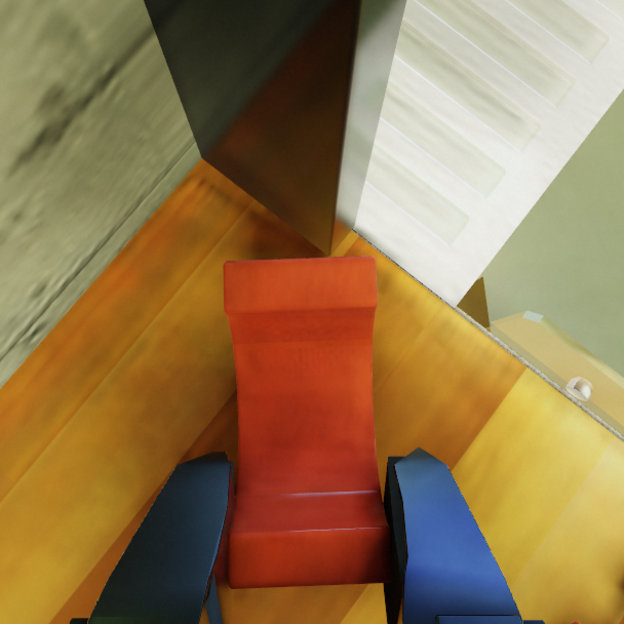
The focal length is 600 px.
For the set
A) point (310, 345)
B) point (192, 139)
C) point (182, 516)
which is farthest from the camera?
point (192, 139)

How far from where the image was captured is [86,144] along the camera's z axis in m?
0.12

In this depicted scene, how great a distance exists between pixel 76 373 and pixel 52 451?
0.070ft

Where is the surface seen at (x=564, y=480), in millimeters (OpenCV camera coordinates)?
(69, 46, 164)

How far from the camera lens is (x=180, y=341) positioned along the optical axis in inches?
6.46

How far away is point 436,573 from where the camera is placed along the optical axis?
0.10m

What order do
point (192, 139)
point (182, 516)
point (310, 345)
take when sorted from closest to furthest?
point (182, 516) → point (310, 345) → point (192, 139)

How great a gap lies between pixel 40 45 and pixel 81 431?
10.3cm

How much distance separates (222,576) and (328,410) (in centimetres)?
4.1

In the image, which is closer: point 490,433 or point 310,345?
point 310,345

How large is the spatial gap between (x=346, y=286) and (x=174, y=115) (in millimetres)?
60

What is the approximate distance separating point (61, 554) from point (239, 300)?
0.304 ft

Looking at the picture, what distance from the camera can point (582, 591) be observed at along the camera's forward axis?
161mm

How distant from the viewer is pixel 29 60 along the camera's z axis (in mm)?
88

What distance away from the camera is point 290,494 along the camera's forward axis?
121 millimetres

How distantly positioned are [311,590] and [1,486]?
3.38 inches

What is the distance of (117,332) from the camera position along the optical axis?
164mm

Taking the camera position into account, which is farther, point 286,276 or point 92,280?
point 92,280

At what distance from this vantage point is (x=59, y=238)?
0.13 meters

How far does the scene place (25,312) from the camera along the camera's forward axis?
0.467 ft

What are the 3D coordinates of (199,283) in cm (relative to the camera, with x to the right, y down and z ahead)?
(-3.1, -0.8, 16.6)

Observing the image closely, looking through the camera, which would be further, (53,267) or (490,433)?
(490,433)

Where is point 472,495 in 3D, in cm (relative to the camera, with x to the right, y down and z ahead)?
(4.4, 5.0, 16.3)
